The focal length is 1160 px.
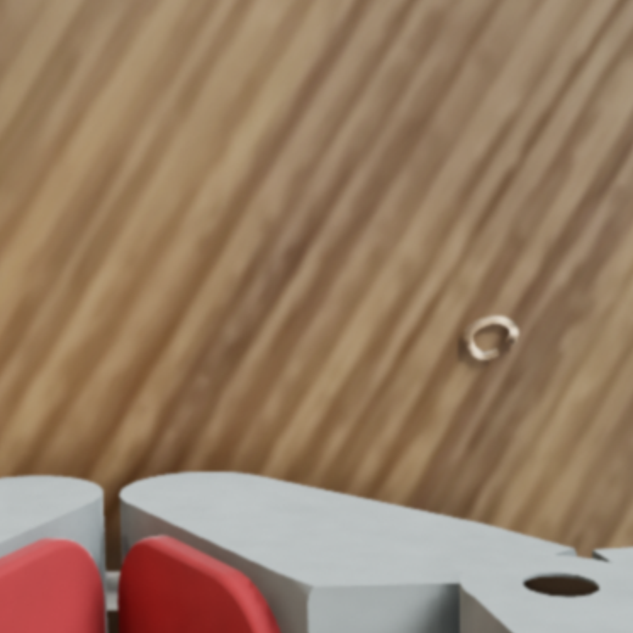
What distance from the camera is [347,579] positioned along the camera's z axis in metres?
0.10

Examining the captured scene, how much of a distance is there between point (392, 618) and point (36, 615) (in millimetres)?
37

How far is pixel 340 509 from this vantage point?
125 millimetres

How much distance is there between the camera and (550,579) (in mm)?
99

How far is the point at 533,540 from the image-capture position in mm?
114

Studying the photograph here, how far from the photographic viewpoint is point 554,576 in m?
0.10

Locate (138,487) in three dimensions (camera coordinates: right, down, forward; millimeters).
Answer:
(-21, 20, 135)

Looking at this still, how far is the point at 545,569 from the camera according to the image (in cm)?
10.1

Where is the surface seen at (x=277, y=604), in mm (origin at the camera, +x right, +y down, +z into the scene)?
(-4, 26, 105)

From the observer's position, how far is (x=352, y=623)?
0.10 metres

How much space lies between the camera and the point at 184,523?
0.12 meters

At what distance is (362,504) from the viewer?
0.418 feet

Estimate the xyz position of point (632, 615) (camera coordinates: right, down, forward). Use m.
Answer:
(0.023, 0.022, 0.090)
